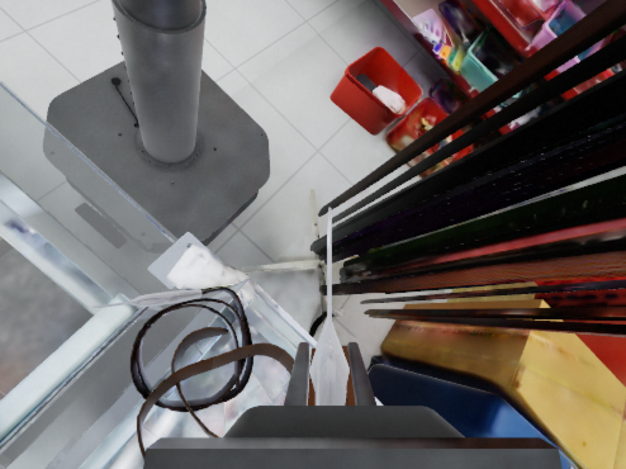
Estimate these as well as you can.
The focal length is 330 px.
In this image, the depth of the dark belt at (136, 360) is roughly 17.3 inches.
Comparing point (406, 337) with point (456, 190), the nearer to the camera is point (456, 190).
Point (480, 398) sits 37.6 inches from the camera.
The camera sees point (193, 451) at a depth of 0.9 inches.
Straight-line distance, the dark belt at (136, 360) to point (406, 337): 49.6 inches.
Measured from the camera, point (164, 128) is 33.7 inches away.
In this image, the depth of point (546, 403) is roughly 37.7 inches.
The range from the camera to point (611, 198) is 16.7 inches.
